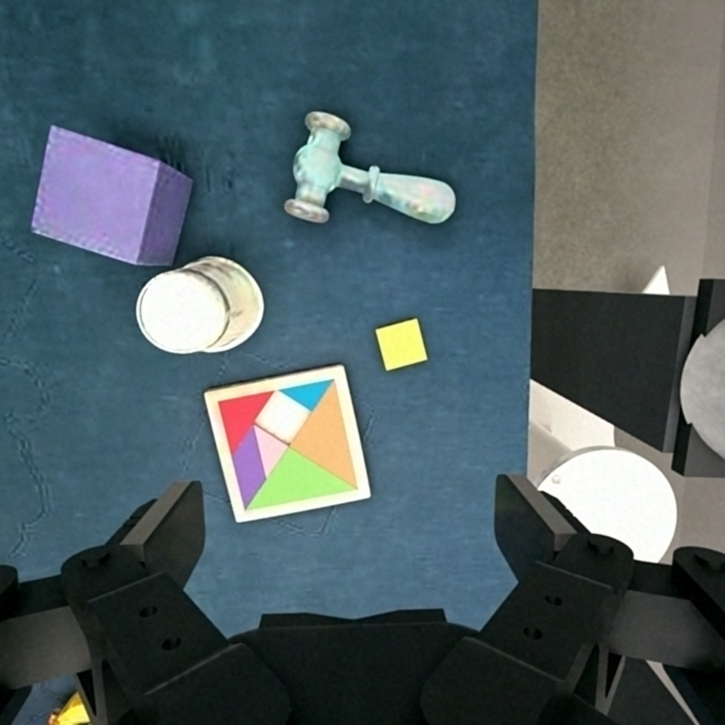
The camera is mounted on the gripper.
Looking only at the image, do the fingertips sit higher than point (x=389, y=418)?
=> No.
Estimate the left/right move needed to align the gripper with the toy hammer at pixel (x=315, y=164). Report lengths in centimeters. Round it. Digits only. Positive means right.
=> -2
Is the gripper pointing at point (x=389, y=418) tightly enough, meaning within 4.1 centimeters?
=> No.
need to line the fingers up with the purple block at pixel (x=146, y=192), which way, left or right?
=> left
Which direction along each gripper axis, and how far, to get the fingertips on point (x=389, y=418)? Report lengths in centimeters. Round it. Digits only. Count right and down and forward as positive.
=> 4, 5, 27
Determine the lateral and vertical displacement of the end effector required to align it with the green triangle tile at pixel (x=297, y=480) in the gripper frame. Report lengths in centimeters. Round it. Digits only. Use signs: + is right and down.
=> -4, 11
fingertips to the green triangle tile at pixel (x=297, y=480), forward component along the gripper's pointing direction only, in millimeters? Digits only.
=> 266
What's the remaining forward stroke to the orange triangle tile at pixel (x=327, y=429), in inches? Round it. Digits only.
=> 10
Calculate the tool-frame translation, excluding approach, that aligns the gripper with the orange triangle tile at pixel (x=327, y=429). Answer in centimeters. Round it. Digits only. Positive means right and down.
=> -2, 6
